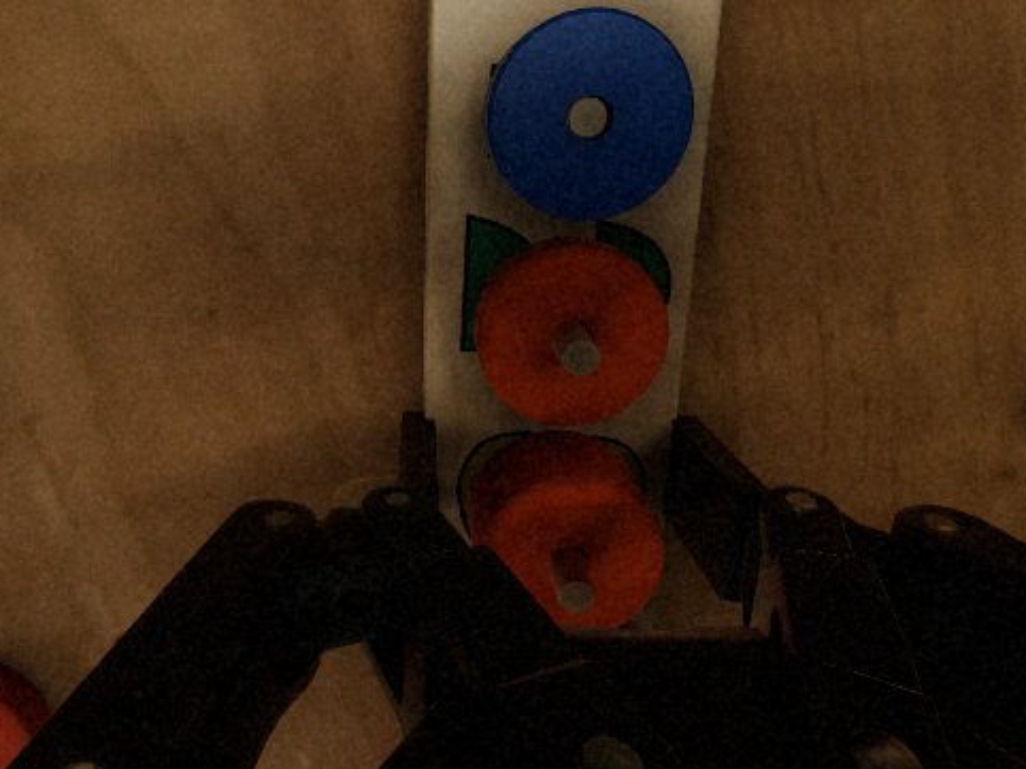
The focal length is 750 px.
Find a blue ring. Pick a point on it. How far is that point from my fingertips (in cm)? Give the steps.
Where the fingertips would meet: at (540, 446), depth ≈ 16.9 cm
Blue ring: at (635, 96), depth ≈ 13.0 cm
Forward = object depth - fingertip depth = 13.0 - 16.9 = -3.9 cm
Right of the fingertips ≈ 1.0 cm
Down from the fingertips ≈ -6.8 cm
Distance = √(forward² + right² + down²) = √((-3.9)² + 1.0² + (-6.8)²) = 7.9 cm
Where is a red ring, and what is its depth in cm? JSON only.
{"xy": [503, 465], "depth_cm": 15.0}
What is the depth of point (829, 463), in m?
0.17
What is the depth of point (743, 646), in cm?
9.1
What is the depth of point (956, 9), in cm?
14.8
